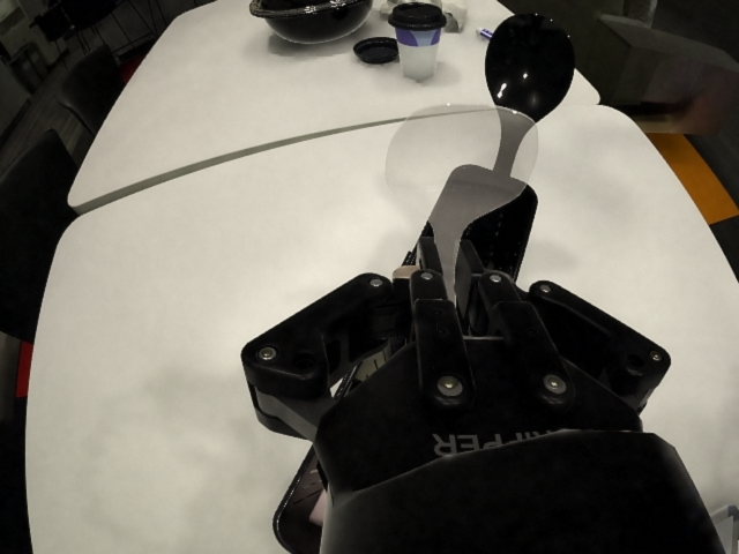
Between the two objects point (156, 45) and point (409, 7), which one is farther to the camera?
point (156, 45)

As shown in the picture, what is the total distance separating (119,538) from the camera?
22.5cm

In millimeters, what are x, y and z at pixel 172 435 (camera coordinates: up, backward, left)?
(-146, -276, 181)

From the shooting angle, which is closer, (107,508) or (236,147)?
(107,508)

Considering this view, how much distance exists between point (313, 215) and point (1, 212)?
2.349 ft

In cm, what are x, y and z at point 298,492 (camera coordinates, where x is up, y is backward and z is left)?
(-11.1, -16.1, 3.7)

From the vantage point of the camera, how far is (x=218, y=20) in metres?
0.750

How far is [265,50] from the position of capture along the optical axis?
1.935 feet

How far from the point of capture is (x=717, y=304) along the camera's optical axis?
27.1 cm

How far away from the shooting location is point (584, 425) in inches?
2.69

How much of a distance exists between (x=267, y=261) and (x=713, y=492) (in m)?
0.513

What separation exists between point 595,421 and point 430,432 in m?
0.041

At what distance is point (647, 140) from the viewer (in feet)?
1.280

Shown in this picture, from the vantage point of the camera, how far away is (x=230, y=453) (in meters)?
0.266

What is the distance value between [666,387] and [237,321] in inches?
16.37

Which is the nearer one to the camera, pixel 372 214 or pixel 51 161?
pixel 372 214

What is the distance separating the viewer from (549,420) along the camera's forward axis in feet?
0.233
